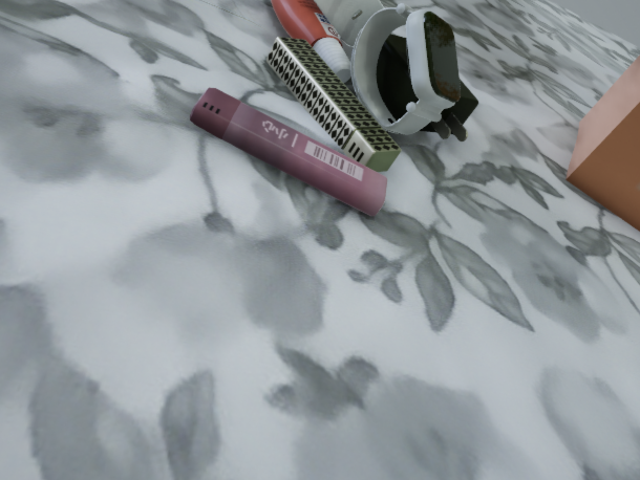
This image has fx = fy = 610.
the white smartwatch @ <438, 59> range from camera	10.4 inches
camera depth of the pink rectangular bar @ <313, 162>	8.9 inches
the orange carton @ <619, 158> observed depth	13.4 inches
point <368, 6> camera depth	12.1 inches
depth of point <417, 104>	10.5 inches
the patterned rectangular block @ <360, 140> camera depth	9.8 inches
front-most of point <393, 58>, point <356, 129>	point <356, 129>
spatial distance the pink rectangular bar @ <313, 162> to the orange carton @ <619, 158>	8.1 inches
